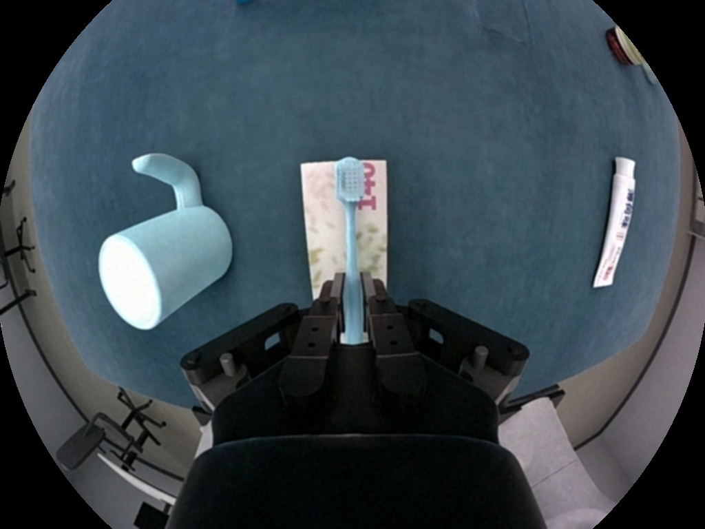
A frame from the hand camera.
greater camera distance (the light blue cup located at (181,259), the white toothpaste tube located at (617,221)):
The white toothpaste tube
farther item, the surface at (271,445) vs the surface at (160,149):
The surface at (160,149)
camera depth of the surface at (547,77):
14.8 cm
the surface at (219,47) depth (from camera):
14.4 cm
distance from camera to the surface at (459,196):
19.8 cm
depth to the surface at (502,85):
15.9 cm
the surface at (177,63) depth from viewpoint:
14.4 cm
